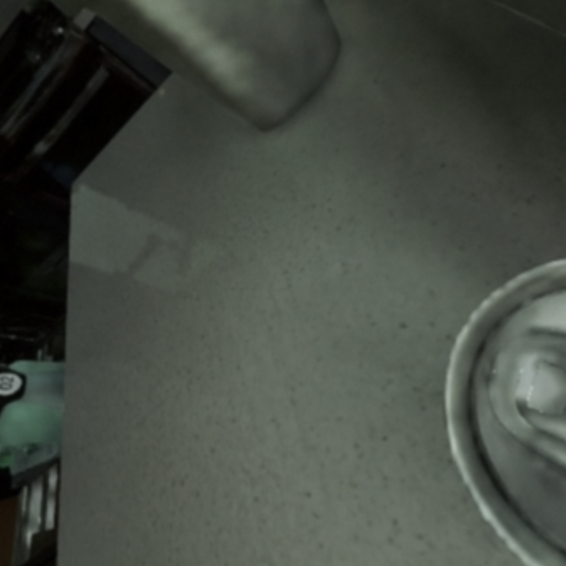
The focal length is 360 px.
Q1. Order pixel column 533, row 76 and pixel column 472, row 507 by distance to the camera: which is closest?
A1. pixel column 472, row 507

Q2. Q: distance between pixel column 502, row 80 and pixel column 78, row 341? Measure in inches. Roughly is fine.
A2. 22

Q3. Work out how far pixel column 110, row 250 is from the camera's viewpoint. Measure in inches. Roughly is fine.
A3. 22

